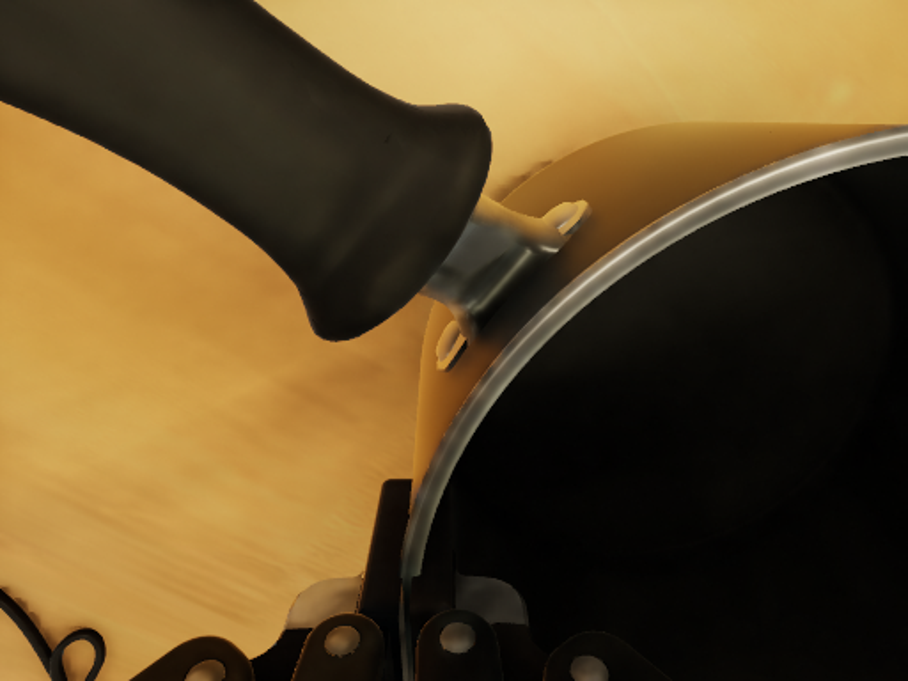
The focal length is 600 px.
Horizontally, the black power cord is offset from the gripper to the left.
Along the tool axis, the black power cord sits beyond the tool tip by 0.087 m.
